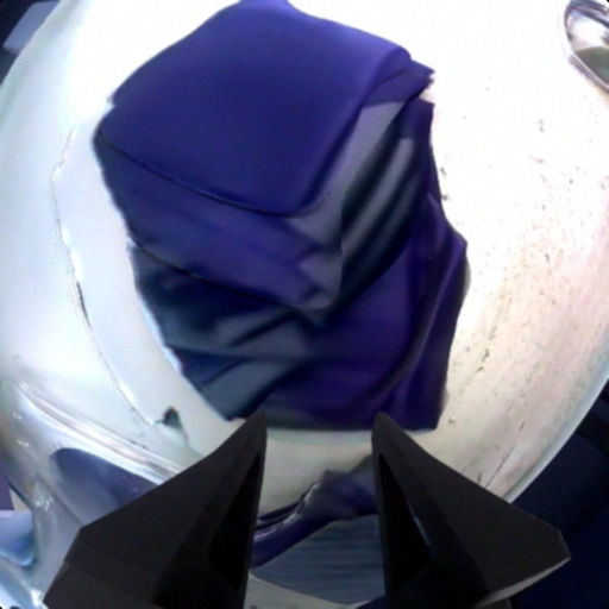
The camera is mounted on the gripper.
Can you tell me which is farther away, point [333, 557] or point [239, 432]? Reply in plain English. Comparing point [239, 432] and point [333, 557], the more distant object is point [333, 557].
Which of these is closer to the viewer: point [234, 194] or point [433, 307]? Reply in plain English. When point [234, 194] and point [433, 307] are compared by distance to the camera, the closer is point [234, 194].
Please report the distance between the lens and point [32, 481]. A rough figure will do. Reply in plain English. From the lens, point [32, 481] is about 26 cm away.
